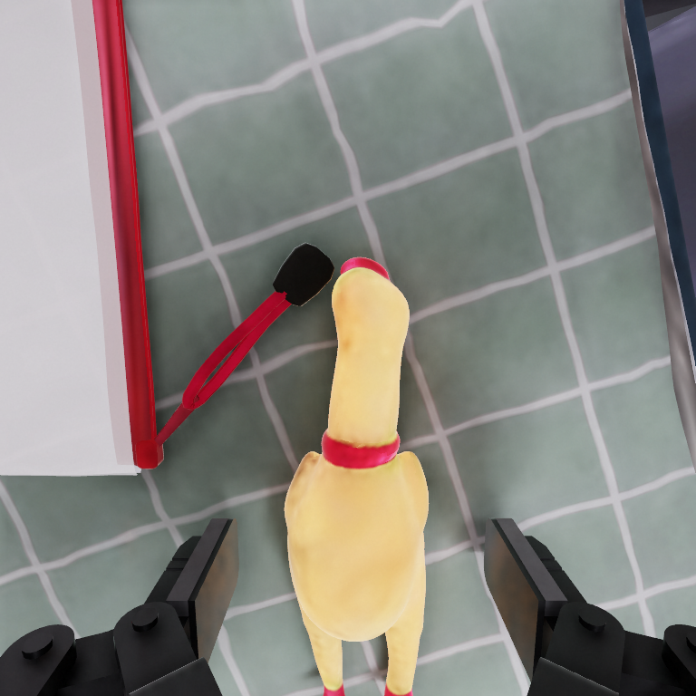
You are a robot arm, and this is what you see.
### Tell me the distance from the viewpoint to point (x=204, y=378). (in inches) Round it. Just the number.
5

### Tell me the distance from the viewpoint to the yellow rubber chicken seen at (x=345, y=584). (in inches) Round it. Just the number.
5

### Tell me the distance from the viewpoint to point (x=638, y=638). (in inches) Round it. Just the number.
4

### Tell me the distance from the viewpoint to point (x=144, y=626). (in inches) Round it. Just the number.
4

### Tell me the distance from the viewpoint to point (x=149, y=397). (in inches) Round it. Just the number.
5

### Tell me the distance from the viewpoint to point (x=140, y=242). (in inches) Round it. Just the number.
5

